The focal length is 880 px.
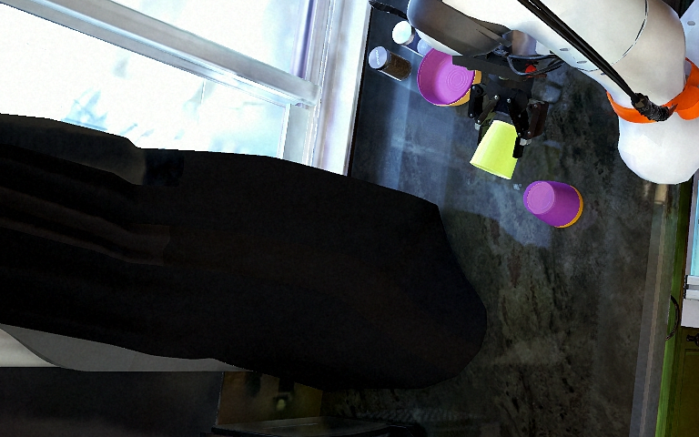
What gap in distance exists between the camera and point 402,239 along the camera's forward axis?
159.0 centimetres

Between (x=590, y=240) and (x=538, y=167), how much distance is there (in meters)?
0.163

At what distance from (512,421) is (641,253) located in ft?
1.187

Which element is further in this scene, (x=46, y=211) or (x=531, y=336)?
(x=531, y=336)

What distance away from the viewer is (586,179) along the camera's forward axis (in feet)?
4.904

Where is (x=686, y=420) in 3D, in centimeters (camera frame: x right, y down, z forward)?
(65.4, 39.1, 170.0)

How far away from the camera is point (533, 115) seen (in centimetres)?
143.1

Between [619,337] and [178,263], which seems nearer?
[178,263]

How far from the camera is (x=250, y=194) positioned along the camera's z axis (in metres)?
1.374

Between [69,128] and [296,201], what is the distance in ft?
1.345

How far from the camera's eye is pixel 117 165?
1.187 meters

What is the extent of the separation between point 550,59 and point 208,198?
0.668 meters

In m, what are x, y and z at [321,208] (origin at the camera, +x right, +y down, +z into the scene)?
(-0.046, -0.016, 1.450)

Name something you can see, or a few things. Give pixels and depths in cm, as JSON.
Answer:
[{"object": "lime green cup", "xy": [487, 152], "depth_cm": 147.8}, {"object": "purple pink cup", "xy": [541, 196], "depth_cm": 143.3}, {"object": "spice jar", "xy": [403, 69], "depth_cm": 171.2}]

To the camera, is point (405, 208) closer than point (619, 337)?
No

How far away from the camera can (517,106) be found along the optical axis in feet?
4.769

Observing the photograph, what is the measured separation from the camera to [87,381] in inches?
51.27

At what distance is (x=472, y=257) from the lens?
1602mm
